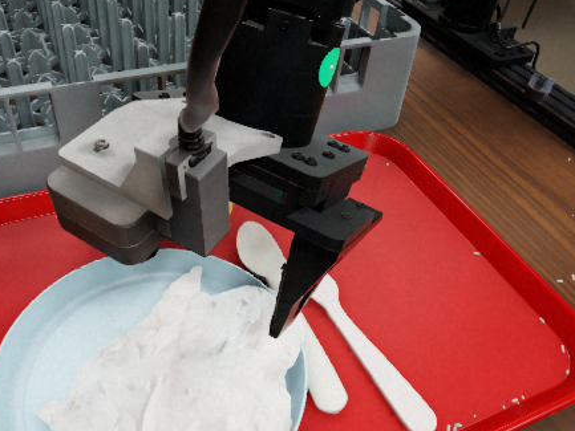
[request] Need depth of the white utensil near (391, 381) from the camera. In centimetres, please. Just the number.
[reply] 34.3
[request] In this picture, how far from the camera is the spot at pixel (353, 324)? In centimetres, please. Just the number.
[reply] 37.3
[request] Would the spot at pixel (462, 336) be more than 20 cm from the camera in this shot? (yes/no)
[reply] yes
